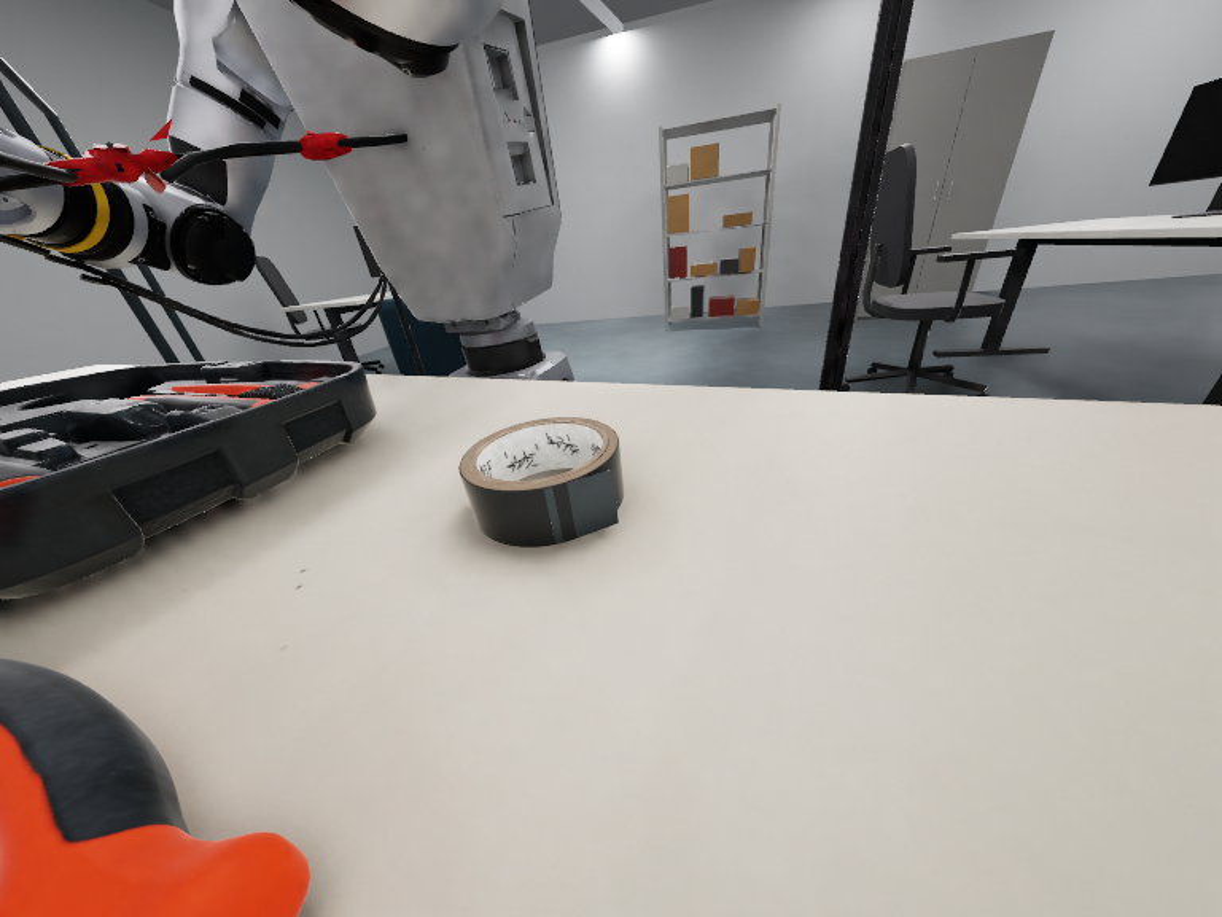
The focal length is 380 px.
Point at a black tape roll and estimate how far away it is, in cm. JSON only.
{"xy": [514, 448], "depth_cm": 12.9}
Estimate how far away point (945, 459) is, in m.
0.12
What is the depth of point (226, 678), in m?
0.08
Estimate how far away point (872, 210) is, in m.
0.65
